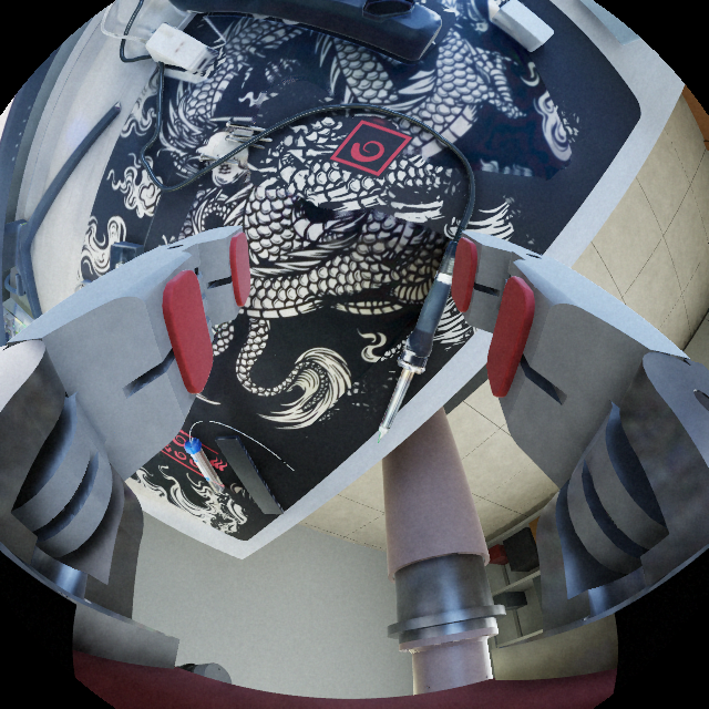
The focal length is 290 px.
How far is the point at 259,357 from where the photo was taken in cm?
27.0

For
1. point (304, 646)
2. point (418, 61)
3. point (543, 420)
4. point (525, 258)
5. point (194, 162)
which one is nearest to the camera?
point (543, 420)

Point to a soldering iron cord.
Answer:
[285,122]

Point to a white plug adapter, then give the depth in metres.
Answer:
(204, 58), 0.126 metres

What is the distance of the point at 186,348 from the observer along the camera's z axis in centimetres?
6.3

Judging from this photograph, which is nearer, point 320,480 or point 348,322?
point 348,322

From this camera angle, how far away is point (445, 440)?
512 mm

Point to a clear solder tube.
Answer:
[214,480]

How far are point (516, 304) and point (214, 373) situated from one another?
0.287 metres

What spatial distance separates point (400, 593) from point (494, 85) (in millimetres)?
566

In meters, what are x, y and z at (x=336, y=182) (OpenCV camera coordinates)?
(-0.014, -0.131, 0.197)

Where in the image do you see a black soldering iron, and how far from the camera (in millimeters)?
(438, 301), 223 millimeters

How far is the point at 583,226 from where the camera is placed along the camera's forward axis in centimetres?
19.9

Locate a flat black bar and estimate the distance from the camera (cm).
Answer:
(245, 465), 34.0 cm

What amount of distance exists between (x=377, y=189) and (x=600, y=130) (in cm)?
23.7

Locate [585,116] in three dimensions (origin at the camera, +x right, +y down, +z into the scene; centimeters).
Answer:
(21.1, -21.7, 14.5)

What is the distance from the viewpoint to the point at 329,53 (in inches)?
5.58

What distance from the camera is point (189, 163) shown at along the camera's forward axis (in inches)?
7.23

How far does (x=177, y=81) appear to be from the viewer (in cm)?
14.2

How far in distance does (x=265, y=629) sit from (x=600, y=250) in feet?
8.059

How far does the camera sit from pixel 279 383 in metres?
0.284

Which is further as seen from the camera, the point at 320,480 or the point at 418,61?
the point at 320,480
